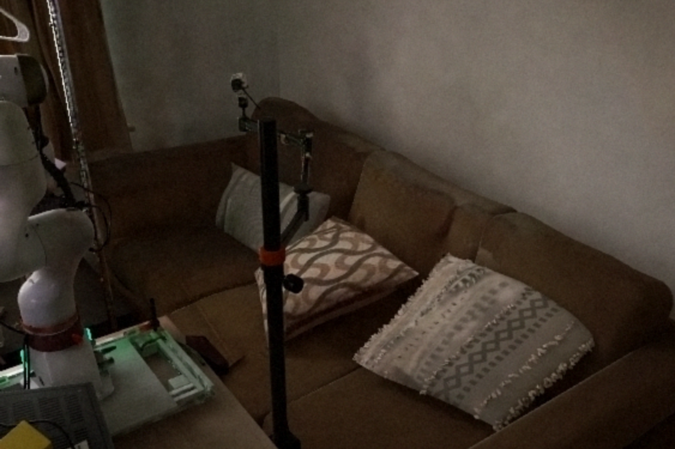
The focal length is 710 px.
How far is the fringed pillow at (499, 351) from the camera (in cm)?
214.6
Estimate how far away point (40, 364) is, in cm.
153.5
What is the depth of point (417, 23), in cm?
275.1
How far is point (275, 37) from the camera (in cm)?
348.9
